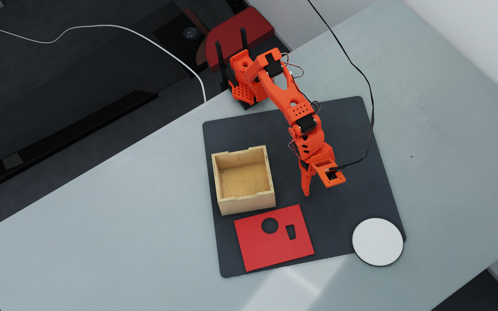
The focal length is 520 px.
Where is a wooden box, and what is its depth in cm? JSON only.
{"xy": [240, 175], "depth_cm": 121.1}
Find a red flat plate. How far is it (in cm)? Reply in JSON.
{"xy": [257, 243], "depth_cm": 113.3}
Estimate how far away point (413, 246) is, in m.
1.11
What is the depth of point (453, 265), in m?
1.08
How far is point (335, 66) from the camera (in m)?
1.35
